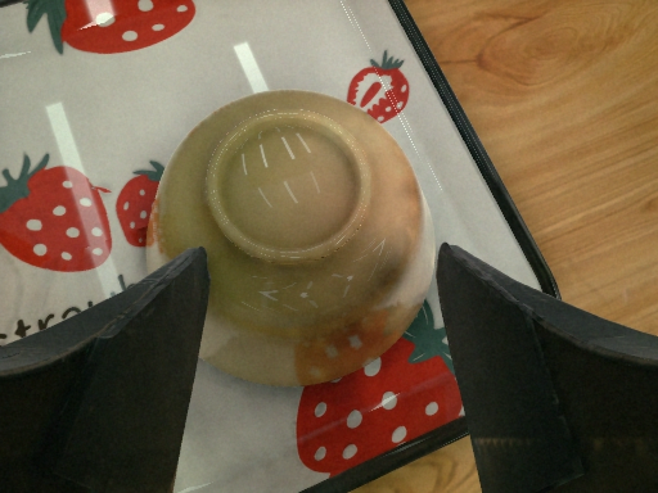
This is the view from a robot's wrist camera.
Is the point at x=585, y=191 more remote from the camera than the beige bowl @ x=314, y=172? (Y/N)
Y
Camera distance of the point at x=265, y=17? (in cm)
~24.9 cm
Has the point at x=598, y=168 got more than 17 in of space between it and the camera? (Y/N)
N
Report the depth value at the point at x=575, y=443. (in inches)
~3.1 in
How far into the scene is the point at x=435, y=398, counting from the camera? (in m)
~0.195 m
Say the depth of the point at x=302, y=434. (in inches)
~7.6 in
